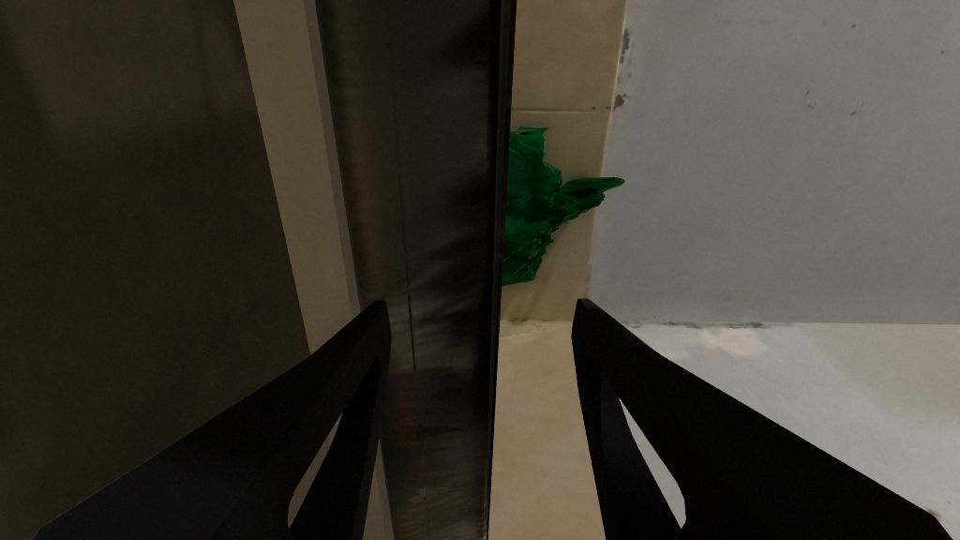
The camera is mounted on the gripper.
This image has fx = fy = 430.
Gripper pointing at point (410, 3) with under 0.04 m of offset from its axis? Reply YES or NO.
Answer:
NO.
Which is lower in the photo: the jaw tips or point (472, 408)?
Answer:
Point (472, 408).
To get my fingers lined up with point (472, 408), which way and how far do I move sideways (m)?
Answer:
Left: 0.003 m.
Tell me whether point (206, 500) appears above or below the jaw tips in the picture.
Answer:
Below.
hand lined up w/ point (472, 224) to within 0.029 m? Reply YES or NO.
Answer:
YES.
